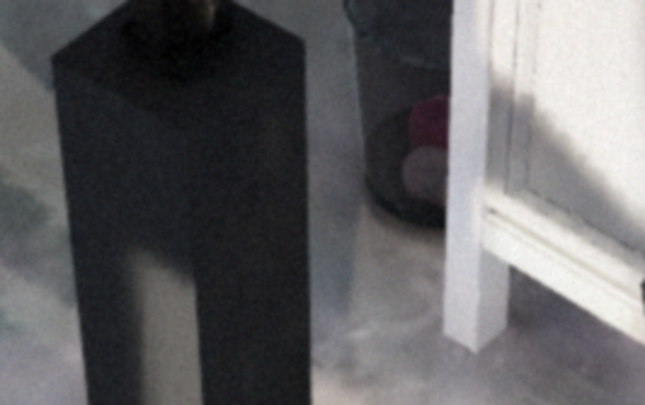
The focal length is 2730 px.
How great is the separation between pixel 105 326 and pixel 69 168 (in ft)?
0.565

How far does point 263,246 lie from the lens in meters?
2.242

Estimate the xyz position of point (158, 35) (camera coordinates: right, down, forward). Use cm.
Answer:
(-12.4, -12.7, 208.6)

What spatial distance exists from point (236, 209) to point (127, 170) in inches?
3.70

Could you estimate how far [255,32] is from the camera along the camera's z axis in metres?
2.150

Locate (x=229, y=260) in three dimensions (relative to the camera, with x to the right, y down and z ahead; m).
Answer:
(-0.075, 0.047, 2.208)

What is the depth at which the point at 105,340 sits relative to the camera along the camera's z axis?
2.333 meters

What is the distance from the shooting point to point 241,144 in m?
2.139

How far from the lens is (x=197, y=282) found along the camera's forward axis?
2.184 meters

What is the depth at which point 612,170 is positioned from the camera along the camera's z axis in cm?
265.7

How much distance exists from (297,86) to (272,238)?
149 mm

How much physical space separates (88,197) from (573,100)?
0.611 meters

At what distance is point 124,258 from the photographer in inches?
87.87

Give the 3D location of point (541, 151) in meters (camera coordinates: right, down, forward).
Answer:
(0.219, -0.051, 2.715)

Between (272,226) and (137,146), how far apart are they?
168 mm

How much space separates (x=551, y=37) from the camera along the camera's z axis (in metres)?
2.608

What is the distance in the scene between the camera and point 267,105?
2.144 m
